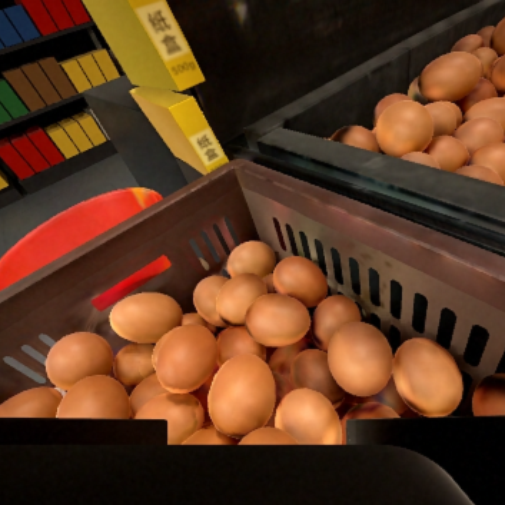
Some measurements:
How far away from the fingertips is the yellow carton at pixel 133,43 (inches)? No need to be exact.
12 inches.

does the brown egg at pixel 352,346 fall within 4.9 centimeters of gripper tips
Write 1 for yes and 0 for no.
0

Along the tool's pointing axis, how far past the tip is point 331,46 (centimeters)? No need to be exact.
26 centimeters.

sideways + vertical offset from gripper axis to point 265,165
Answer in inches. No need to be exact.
Left: 1 inch, up: 6 inches.

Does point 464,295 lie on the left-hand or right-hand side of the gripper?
Right.

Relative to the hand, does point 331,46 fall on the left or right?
Right.

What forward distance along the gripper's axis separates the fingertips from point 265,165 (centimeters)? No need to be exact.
18 centimeters.

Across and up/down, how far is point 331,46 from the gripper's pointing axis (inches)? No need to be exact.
Right: 2 inches, up: 13 inches.

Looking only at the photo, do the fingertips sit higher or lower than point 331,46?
The fingertips are lower in the photo.

